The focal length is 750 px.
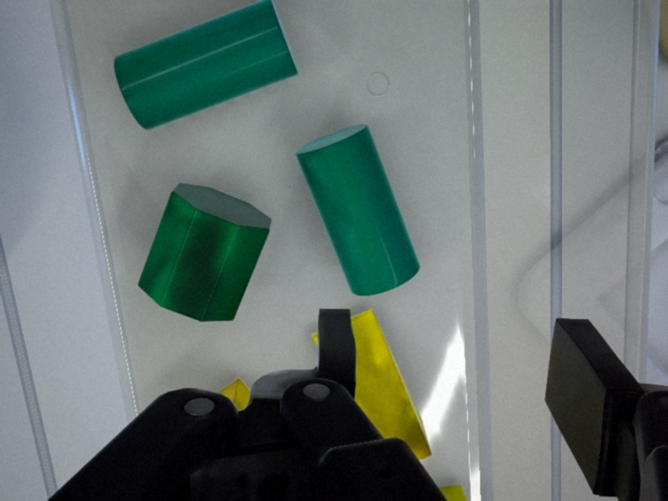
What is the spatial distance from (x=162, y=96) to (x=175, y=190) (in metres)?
0.034

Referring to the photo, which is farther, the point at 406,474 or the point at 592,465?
the point at 592,465

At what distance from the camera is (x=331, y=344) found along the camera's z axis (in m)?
0.145

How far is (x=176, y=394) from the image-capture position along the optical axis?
0.390 ft

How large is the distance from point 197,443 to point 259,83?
7.26 inches

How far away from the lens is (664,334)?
1.053 ft

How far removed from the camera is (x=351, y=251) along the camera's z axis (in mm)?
280

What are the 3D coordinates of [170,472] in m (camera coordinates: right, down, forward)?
(-0.022, 0.030, 0.102)

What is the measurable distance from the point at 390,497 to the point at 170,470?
0.032 meters

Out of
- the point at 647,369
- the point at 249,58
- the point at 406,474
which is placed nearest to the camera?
the point at 406,474

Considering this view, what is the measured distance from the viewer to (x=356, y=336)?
12.38 inches

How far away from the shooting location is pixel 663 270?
313 millimetres

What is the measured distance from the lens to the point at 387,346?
1.026 ft

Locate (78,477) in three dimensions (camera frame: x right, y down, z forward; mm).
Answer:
(-33, 30, 97)

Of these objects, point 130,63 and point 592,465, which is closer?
point 592,465

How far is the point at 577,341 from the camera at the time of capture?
0.499ft

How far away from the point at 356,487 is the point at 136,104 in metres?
0.205
